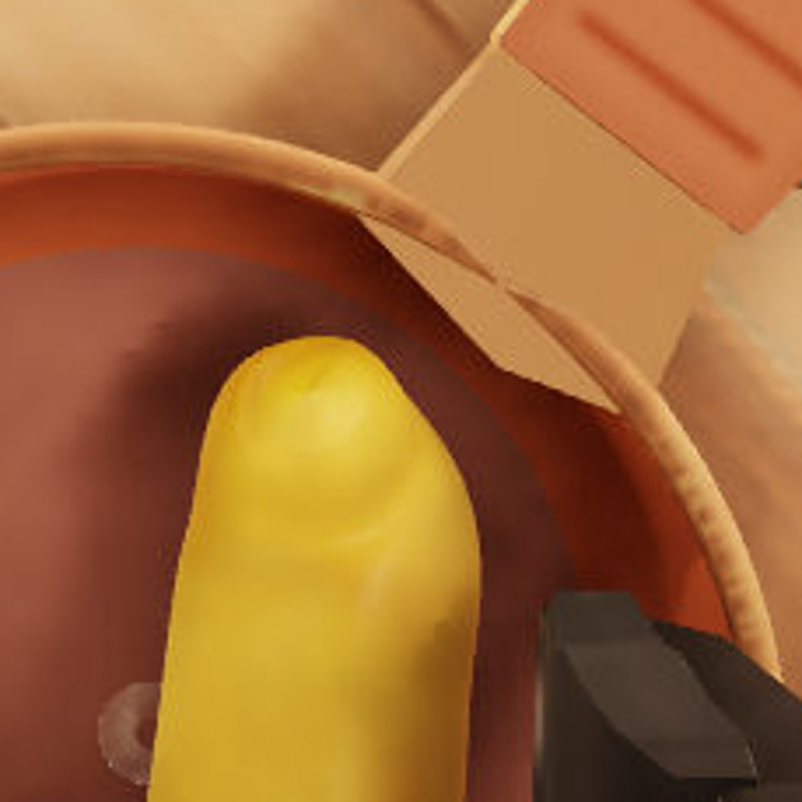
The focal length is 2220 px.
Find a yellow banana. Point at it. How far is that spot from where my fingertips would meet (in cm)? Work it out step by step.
Where the fingertips would meet: pixel (259, 768), depth ≈ 15.2 cm
Yellow banana: pixel (288, 793), depth ≈ 15.1 cm
Forward = object depth - fingertip depth = 15.1 - 15.2 = -0.1 cm
Right of the fingertips ≈ 0.2 cm
Down from the fingertips ≈ 0.1 cm
Distance = sqrt(forward^2 + right^2 + down^2) = sqrt((-0.1)^2 + 0.2^2 + 0.1^2) = 0.2 cm
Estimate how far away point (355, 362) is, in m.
0.147
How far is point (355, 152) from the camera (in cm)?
16.8
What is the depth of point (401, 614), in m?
0.150
